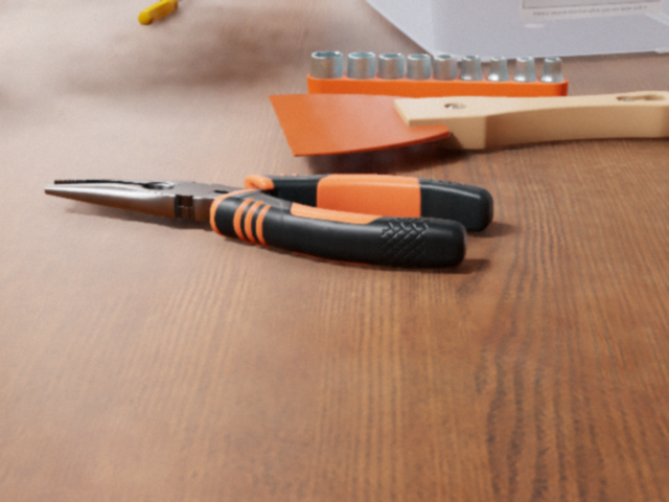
(1) camera to the orange scraper near (450,116) distance pls
Solution: Estimated at 66.2cm.
(2) i need the depth for the steel socket near (324,70)
Solution: The depth is 75.4cm.
(3) How far is the steel socket near (324,70) to the surface at (279,40)?
Solution: 15.2cm or so.
